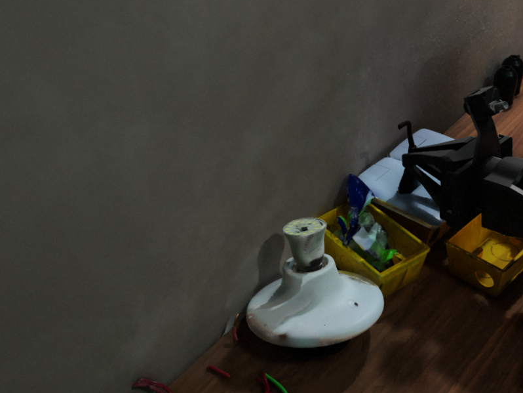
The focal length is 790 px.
Quick check: width of the white lamp holder @ (281, 305) in cm?
Answer: approx. 9.3 cm
How far back from the lens is the led bulb without cover @ (309, 247) in cm?
Answer: approx. 75.1 cm
Estimate the distance from the camera to the white lamp holder @ (281, 305). [cm]
Answer: approx. 76.4 cm
